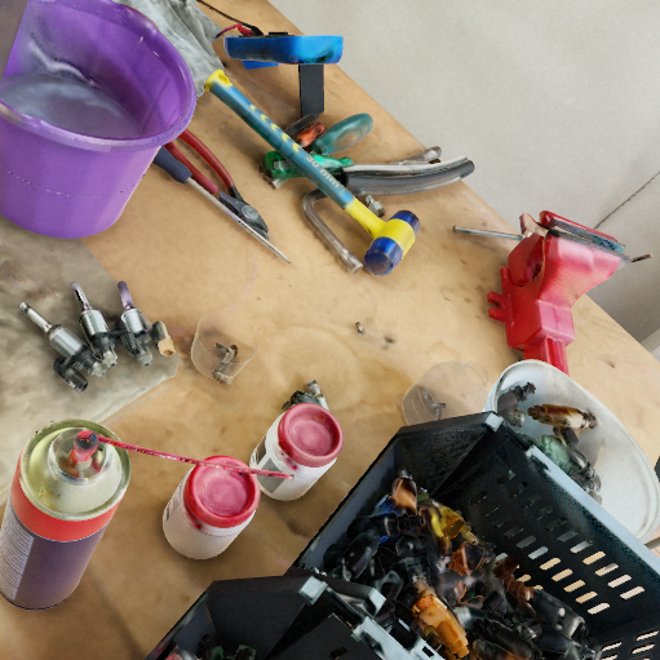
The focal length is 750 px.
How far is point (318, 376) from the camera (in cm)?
66.7
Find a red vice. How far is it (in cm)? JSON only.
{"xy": [534, 268], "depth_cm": 81.2}
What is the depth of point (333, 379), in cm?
67.3
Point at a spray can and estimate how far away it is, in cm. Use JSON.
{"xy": [47, 545], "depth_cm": 38.3}
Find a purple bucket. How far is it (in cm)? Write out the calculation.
Pixel: (63, 84)
Edge pixels: (24, 228), (134, 8)
Span in pixels = √((134 - 24)² + (228 - 8)²) = 246 px
Physical span ≈ 20.2 cm
Depth = focal length × physical span / span in pixels = 750 × 20.2 / 246 = 61.6 cm
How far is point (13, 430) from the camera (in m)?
0.529
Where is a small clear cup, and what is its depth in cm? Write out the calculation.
Pixel: (229, 335)
Edge pixels: (199, 369), (245, 316)
Span in pixels = √((245 - 199)² + (369 - 316)²) = 70 px
Physical span ≈ 5.9 cm
Depth = focal length × physical span / span in pixels = 750 × 5.9 / 70 = 63.2 cm
